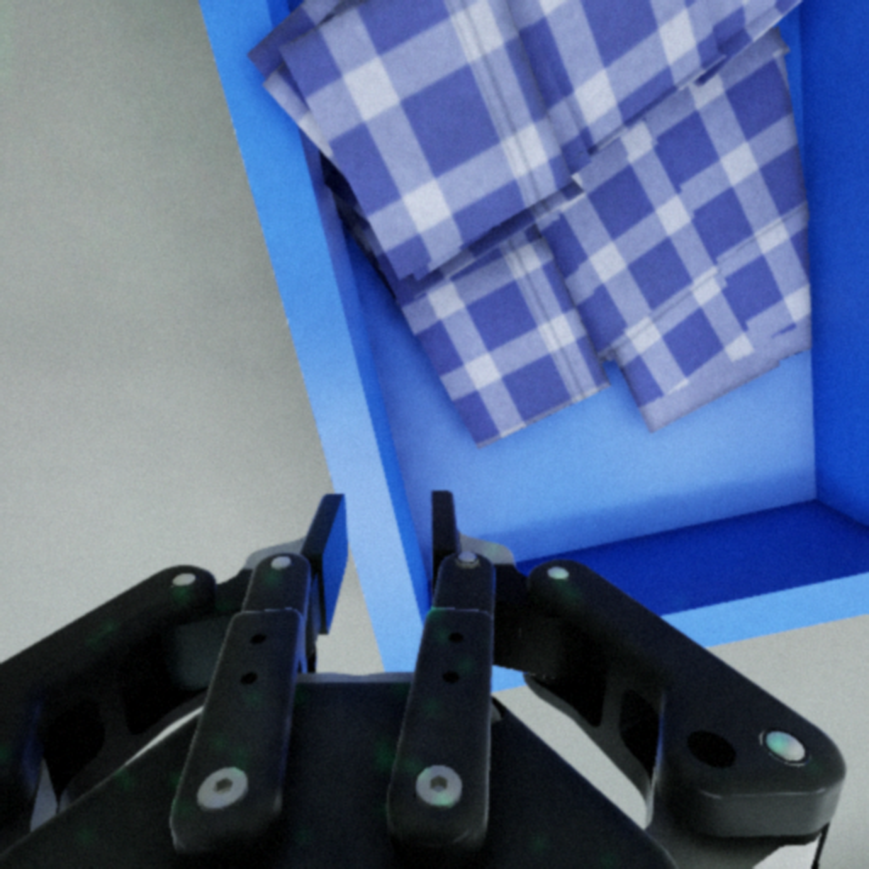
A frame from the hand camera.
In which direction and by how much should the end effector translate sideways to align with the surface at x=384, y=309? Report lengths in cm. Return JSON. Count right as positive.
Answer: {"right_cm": -1.1}
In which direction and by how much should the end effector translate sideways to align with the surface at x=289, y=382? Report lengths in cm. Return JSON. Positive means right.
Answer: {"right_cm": -6.3}
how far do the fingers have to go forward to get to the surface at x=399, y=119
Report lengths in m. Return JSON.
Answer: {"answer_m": 0.065}
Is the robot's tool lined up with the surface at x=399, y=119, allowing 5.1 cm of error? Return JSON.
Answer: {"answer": false}
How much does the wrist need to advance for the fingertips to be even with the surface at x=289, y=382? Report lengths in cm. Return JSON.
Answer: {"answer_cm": 14.8}
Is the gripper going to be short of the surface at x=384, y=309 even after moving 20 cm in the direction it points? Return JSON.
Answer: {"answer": false}
